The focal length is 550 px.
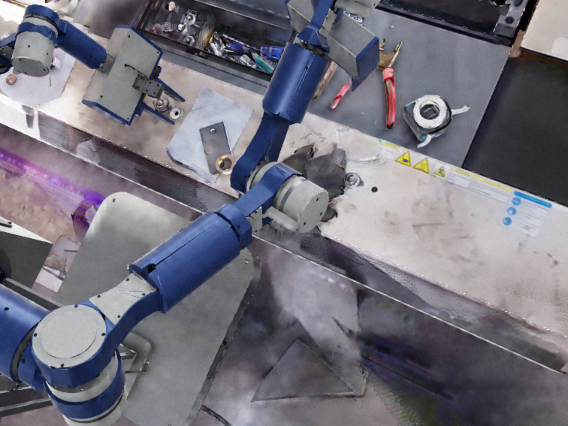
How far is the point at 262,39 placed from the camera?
4.079 feet

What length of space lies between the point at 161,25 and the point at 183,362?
866 millimetres

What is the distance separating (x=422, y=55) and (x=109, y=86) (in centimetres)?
58.9

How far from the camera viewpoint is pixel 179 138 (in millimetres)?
1108

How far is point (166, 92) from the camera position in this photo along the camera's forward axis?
1.07 m

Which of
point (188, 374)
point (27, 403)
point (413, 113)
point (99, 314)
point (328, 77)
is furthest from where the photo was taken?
point (188, 374)

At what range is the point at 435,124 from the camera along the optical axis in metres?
0.98

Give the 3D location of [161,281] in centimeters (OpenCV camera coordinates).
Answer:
(-12.9, 7.2, 58.3)

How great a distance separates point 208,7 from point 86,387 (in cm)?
91.1

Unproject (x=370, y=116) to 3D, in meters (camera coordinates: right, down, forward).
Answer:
(0.167, -0.185, 1.065)

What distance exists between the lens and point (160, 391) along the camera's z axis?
1.49m

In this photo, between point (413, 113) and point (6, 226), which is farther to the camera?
point (413, 113)

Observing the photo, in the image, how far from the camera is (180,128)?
1.11 metres

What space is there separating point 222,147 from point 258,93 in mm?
139

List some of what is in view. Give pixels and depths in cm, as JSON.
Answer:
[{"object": "dark metal plate", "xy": [216, 149], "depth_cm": 108.3}, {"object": "red handled pliers", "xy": [391, 103], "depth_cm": 104.2}, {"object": "black tool tray", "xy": [239, 31], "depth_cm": 125.9}, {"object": "small tape roll", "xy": [433, 123], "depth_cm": 97.8}, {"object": "pale rectangular sheet", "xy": [225, 108], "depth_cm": 110.1}]

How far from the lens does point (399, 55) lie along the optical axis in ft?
3.54

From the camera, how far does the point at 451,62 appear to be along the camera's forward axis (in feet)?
3.46

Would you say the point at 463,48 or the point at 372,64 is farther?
the point at 463,48
